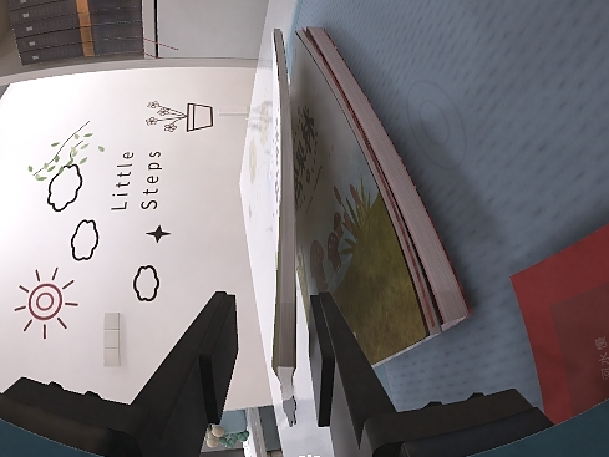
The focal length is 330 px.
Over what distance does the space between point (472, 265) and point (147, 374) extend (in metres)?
1.435

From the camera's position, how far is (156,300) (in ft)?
4.530

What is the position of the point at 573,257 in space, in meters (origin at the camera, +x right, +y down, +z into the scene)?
(0.067, 0.008, 0.063)

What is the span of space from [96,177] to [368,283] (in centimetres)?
195.4

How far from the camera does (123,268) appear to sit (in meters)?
1.416

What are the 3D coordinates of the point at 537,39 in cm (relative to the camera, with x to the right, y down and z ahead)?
(7.4, -5.7, 7.3)

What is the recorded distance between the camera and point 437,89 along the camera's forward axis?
123mm

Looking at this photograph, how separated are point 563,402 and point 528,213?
0.058 meters

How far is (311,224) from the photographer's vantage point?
9.76 inches

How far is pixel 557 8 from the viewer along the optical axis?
0.204ft

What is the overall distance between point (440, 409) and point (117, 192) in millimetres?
1916

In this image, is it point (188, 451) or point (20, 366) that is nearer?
point (188, 451)

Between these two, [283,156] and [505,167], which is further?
[283,156]

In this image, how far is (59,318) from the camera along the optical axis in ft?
3.906

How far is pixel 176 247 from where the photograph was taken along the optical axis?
154.9 cm

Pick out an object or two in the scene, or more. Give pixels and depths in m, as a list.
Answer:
- thin book (284,186): 0.130 m

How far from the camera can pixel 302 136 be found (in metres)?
0.252

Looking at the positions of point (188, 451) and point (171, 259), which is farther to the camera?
point (171, 259)
